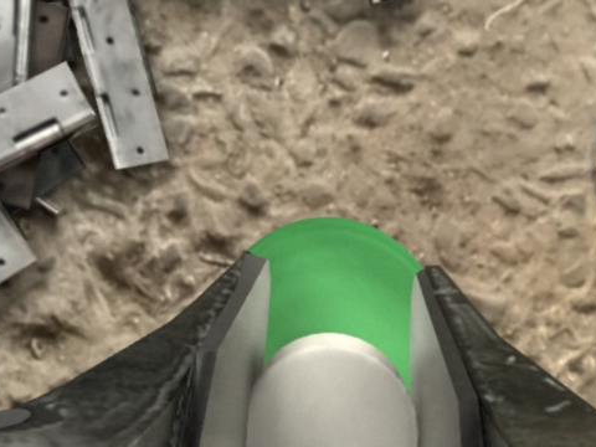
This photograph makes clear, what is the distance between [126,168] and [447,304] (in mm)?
383

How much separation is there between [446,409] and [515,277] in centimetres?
39.4

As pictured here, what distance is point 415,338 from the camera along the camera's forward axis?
0.14 meters

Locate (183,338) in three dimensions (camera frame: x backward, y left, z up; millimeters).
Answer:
(-102, 15, -15)

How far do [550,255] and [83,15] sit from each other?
318mm

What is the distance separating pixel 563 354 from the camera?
0.47 meters

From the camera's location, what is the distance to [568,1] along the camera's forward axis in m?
0.48

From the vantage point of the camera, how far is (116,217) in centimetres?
47.9

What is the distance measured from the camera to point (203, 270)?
1.562ft

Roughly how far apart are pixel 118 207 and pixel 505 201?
9.34 inches

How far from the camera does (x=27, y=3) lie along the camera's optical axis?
45.9 centimetres

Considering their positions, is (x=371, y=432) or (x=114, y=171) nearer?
(x=371, y=432)

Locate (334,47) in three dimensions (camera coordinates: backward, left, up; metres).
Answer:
(-0.483, -0.023, 0.109)

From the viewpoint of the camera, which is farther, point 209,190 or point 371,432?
point 209,190

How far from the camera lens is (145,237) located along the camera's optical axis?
0.48m

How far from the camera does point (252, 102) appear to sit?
482 mm
